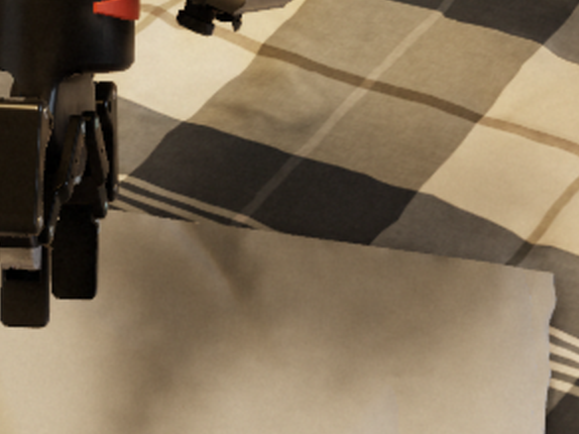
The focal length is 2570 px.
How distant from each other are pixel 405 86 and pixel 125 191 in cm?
18.0

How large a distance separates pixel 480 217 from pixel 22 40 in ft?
1.218

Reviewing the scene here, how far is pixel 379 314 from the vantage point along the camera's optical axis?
1365 mm

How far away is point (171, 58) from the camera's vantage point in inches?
61.74

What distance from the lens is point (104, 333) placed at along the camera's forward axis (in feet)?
4.516

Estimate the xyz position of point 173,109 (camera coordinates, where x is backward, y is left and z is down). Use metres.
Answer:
(-1.530, 0.069, -0.064)

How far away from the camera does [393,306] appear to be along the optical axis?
1368mm

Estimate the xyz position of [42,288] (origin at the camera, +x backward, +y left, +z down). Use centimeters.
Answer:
(-114.2, 11.0, 3.2)

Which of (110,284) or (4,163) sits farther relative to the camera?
(110,284)

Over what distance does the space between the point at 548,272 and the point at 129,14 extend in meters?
0.328

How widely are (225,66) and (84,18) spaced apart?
0.418 meters

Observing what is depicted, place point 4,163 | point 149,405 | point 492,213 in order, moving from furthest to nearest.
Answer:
point 492,213 > point 149,405 > point 4,163

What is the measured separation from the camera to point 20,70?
45.09 inches

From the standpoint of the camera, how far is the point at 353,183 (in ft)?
4.798

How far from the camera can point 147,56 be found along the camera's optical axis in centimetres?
157.1

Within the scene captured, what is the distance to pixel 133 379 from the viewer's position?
4.418 feet

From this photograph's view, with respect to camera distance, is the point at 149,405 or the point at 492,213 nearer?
the point at 149,405
